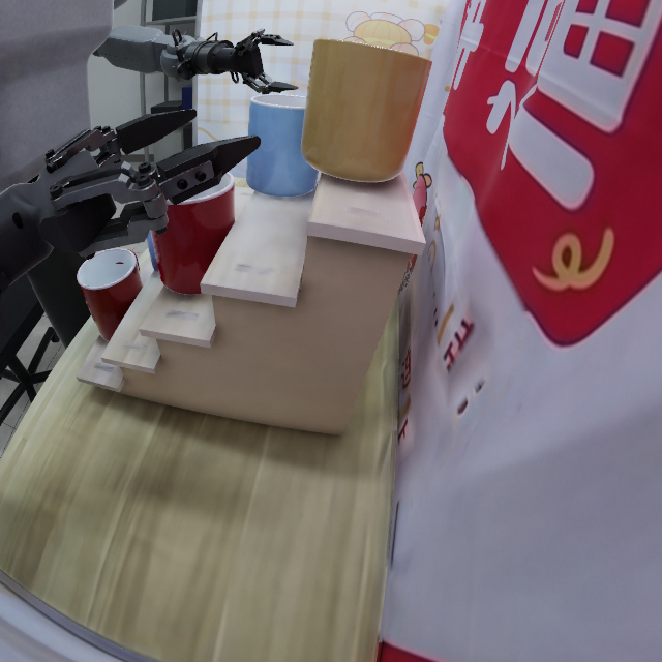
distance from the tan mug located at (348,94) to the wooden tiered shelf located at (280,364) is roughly 22.9 centimetres
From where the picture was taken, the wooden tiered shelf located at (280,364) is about 31.0 centimetres away.
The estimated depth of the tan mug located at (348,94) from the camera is 17.9 centimetres.
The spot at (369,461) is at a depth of 38.7 centimetres.
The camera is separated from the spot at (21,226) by 11.8 centimetres.
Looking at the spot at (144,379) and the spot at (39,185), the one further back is the spot at (144,379).
